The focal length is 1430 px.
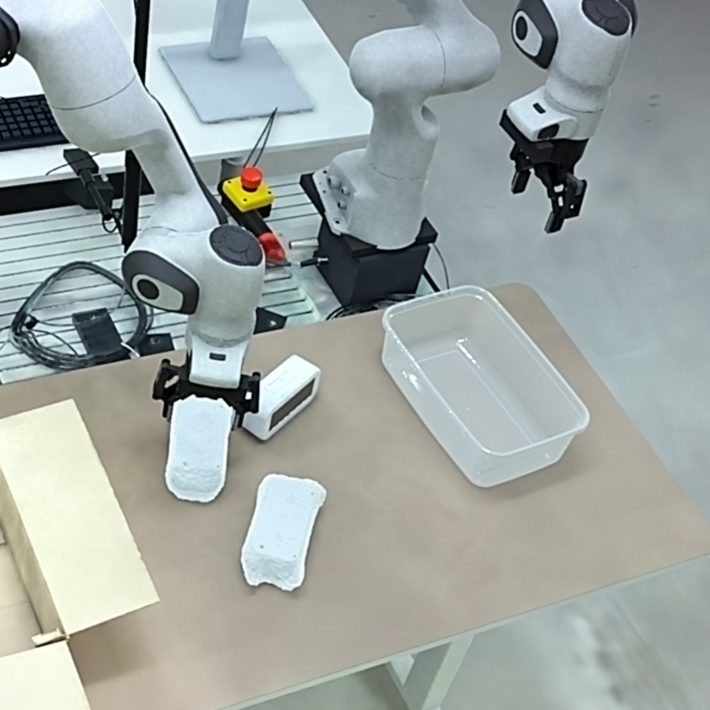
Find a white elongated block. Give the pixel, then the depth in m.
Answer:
[264,543], 1.910 m

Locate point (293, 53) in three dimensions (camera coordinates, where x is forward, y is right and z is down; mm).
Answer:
(2954, -126, -619)

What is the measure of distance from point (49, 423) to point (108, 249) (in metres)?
0.707

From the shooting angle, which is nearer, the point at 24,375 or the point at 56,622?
the point at 56,622

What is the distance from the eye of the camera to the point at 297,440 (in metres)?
2.122

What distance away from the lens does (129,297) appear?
8.106ft

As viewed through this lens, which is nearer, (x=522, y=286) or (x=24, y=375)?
(x=24, y=375)

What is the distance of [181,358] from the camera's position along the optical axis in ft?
7.182

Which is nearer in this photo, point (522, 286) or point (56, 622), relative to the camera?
point (56, 622)

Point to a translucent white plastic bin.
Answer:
[497,431]

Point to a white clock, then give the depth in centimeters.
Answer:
(294,377), 211.2 centimeters

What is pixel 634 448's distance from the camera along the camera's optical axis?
2255 mm

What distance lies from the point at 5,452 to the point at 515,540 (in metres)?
0.737

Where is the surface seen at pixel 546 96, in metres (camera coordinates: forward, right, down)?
(1.945, 0.258, -0.348)

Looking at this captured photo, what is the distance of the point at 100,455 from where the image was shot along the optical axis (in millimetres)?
2025

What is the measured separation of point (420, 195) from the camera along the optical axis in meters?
2.417

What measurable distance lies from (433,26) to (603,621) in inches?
58.51

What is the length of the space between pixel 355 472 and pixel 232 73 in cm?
106.5

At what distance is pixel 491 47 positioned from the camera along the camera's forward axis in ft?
7.412

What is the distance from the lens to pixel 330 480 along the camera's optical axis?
208.2 centimetres
